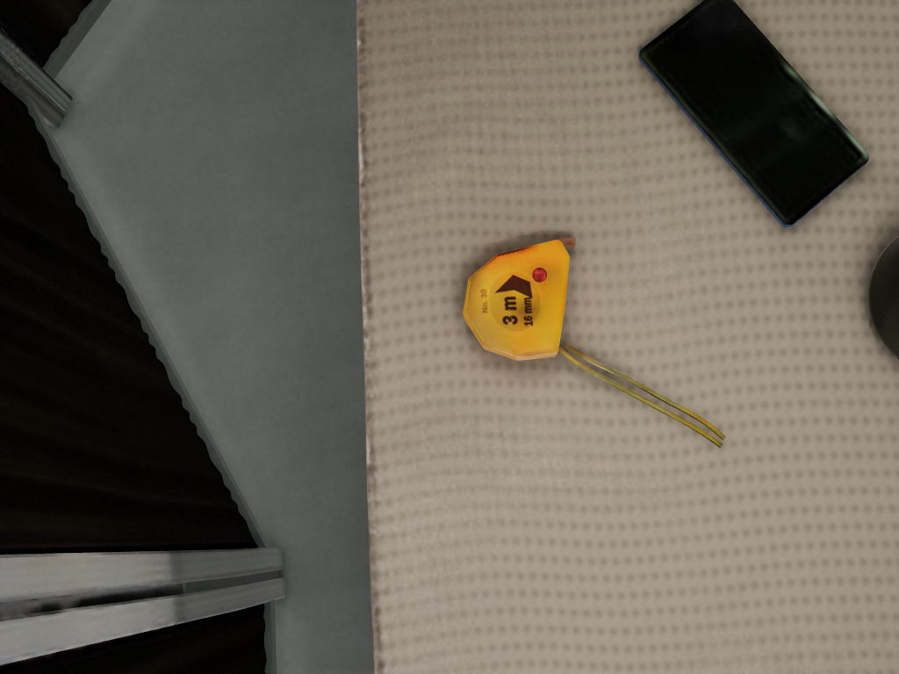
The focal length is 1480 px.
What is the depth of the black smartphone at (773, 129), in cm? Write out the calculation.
Physical size ≈ 15.5 cm
Opposite edges: (678, 19), (829, 194)
Apparent size = √((829 - 678)² + (194 - 19)²) = 231 px
Depth = focal length × physical size / apparent size = 1480 × 15.5 / 231 = 99.3 cm
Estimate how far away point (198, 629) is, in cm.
127.2
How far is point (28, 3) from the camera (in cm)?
157.9
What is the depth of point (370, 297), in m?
0.99
